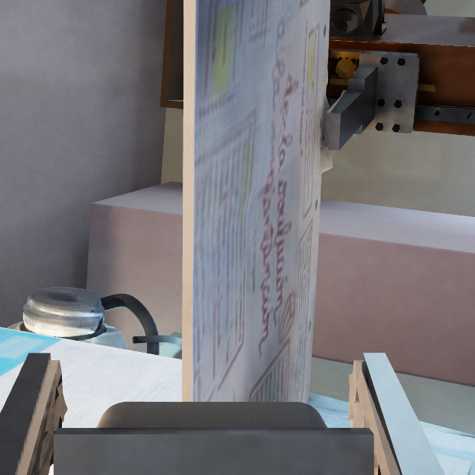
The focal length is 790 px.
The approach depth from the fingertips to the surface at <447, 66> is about 9.4 in.
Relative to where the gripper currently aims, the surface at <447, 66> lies 4.6 in right and 0.3 in up.
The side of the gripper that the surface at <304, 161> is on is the right.
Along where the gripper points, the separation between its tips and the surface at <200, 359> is 2.2 in.
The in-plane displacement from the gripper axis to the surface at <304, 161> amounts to 1.5 in right and 0.4 in down.
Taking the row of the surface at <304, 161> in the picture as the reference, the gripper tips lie below it.
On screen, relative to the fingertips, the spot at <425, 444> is lower.
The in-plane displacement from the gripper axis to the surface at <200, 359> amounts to 0.1 in left and 1.3 in down.
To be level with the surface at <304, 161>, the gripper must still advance 6.2 in.
